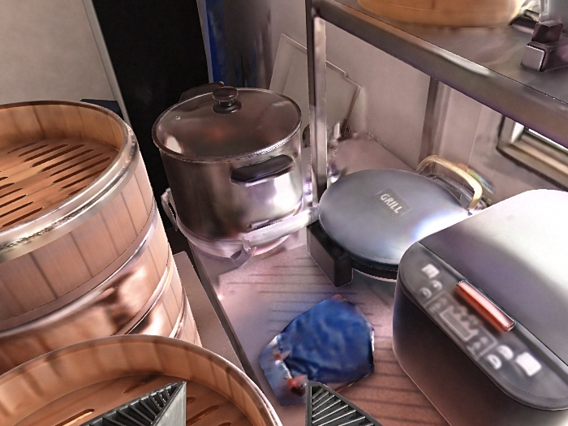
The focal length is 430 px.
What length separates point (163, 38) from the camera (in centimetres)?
161.0

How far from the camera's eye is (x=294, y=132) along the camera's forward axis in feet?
2.481

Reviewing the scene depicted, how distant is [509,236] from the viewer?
1.850 feet

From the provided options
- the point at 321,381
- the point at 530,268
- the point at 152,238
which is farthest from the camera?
the point at 321,381

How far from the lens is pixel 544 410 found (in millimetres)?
418

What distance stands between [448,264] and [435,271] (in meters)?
0.019

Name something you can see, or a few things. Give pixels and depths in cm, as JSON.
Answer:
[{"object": "basket", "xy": [40, 215], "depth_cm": 27.3}, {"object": "grey round electric griddle", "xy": [397, 204], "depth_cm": 78.5}]

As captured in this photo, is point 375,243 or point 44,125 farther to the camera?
point 375,243

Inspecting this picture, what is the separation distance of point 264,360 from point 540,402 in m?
0.391

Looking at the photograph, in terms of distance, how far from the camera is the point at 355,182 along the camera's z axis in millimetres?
853

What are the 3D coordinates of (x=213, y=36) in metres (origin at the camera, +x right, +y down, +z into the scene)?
(-0.233, -0.600, 1.469)

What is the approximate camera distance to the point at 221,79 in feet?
5.225

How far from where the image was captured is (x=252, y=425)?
0.265 m

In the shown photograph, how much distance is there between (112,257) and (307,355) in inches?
16.67

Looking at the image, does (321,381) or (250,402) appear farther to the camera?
(321,381)

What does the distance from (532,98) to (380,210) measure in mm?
418

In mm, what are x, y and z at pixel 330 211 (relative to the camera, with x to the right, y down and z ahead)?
(90, -3, 807)

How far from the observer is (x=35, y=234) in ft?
0.895
